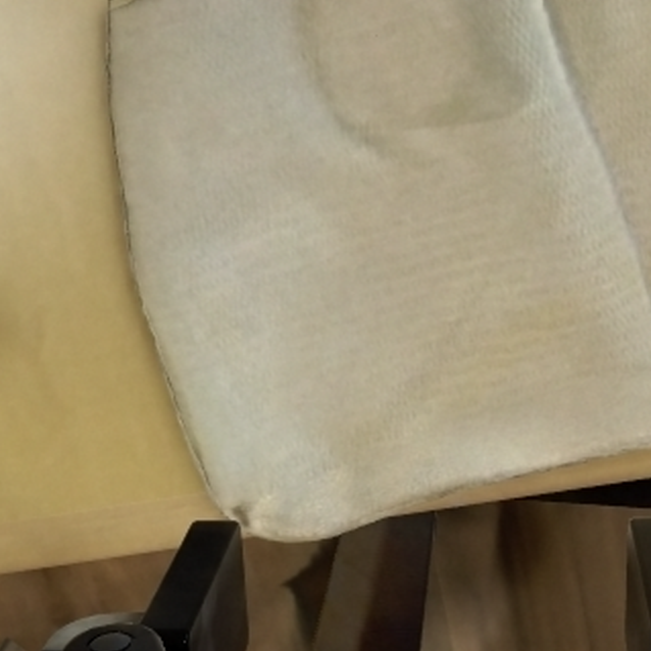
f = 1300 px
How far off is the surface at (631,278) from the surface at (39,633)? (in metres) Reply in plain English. As the crow flies, the surface at (39,633) to the surface at (631,278) is 1.16 m.
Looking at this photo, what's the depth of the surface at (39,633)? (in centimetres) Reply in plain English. The camera sees the surface at (39,633) at a depth of 148 cm.
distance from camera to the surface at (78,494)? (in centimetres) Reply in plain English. The camera is separated from the surface at (78,494) by 53 cm.
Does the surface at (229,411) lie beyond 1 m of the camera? No
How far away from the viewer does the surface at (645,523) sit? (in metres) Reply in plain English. The distance from the camera to the surface at (645,523) is 0.19 m.
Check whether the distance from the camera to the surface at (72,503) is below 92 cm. Yes
